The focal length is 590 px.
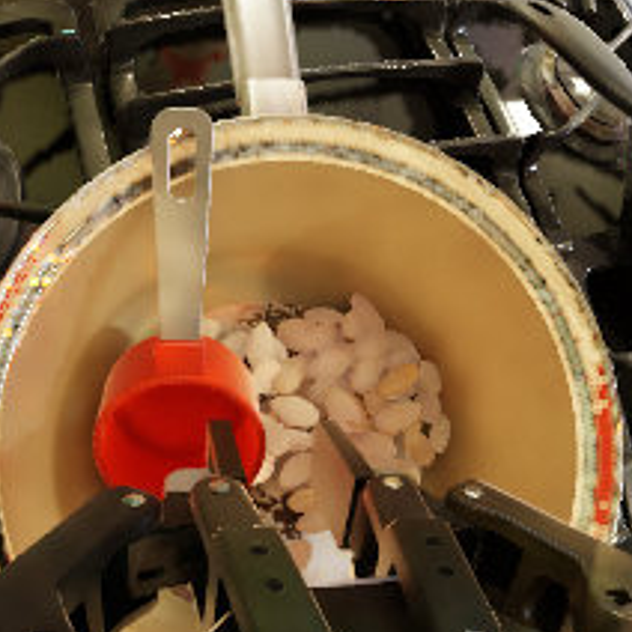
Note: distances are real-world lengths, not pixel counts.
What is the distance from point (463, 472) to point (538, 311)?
3.02 inches

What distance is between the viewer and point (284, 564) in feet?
0.29

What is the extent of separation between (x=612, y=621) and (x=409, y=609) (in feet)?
0.13

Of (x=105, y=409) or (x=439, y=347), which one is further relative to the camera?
(x=439, y=347)

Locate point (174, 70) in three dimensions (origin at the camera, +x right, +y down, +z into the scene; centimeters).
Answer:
(-7.8, -14.6, 32.0)

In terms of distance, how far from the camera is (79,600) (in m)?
0.09

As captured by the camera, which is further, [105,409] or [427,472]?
[427,472]

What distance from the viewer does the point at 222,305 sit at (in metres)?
0.22

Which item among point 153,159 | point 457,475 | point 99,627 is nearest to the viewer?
point 99,627

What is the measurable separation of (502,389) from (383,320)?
5.6cm

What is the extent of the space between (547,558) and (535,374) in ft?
0.29

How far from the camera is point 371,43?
0.36 metres

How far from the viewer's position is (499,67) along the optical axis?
0.39m

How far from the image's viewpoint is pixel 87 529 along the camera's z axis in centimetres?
9.7

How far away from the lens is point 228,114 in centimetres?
32.0

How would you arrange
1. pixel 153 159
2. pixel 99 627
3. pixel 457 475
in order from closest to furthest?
1. pixel 99 627
2. pixel 153 159
3. pixel 457 475

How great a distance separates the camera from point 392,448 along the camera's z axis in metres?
0.22

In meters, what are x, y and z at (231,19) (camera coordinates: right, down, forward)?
(-0.024, -0.097, 0.176)

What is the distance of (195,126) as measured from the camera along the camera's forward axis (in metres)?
0.14

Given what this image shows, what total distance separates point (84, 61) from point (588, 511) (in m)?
0.29

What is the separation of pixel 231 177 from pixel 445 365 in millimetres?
115

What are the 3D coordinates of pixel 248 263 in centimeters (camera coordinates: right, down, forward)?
(-2.5, -2.0, 22.4)
